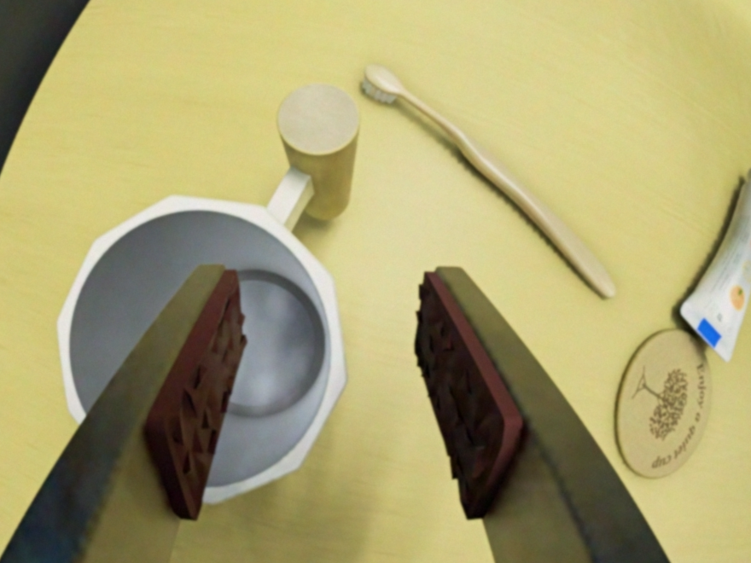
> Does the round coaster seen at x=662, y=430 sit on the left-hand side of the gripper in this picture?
No
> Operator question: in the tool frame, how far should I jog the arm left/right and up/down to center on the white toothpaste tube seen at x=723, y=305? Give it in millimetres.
To line the gripper up with the white toothpaste tube seen at x=723, y=305 in its own frame, it should move 256 millimetres right and 45 millimetres down.
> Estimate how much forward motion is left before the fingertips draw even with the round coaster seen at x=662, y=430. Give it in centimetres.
About 7.7 centimetres, forward only.
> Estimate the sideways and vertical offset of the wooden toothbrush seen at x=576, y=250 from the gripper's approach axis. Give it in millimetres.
The sideways and vertical offset from the gripper's axis to the wooden toothbrush seen at x=576, y=250 is 138 millimetres right and 27 millimetres down.
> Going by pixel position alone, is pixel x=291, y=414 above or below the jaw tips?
In the image, pixel x=291, y=414 is below the jaw tips.
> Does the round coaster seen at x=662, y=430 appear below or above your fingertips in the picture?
The round coaster seen at x=662, y=430 appears below the fingertips in the picture.
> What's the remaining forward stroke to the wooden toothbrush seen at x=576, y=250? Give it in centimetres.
About 12.8 centimetres, forward only.
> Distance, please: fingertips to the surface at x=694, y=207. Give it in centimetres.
It measures 31.0 centimetres.
